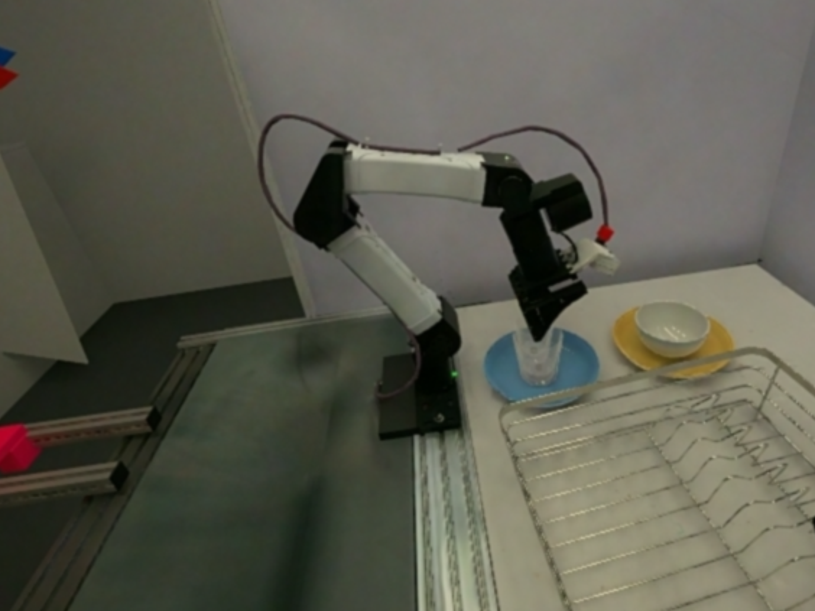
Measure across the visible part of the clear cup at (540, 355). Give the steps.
Actual span: about 7.0 cm
Endpoints: (517, 359), (559, 353)
Span in pixels = sqrt((559 - 517)^2 + (359 - 353)^2) = 42 px
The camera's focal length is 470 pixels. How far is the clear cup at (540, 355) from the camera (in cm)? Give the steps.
Depth = focal length * actual span / span in pixels = 470 * 7.0 / 42 = 78.3 cm
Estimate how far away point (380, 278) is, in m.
0.670
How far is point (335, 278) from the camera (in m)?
1.030
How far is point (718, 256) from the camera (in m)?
1.063
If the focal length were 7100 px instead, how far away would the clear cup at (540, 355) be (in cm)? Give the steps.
Depth = focal length * actual span / span in pixels = 7100 * 7.0 / 42 = 1183.3 cm
